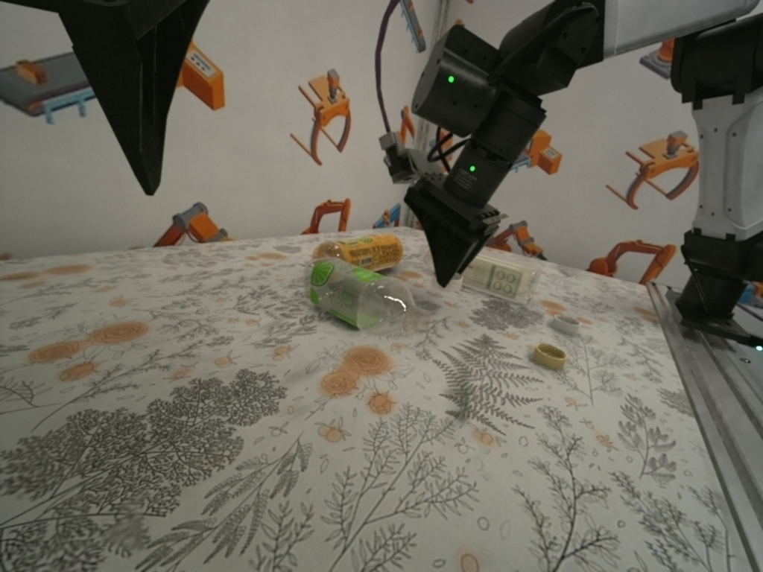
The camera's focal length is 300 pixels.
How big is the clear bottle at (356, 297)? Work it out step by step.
Physical size ≈ 15.8 cm
Edges: (303, 279), (429, 323)
Apparent size = √((429 - 303)² + (323 - 279)²) = 133 px
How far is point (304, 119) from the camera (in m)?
0.689
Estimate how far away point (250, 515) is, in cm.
14.7
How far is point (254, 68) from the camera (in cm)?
57.4
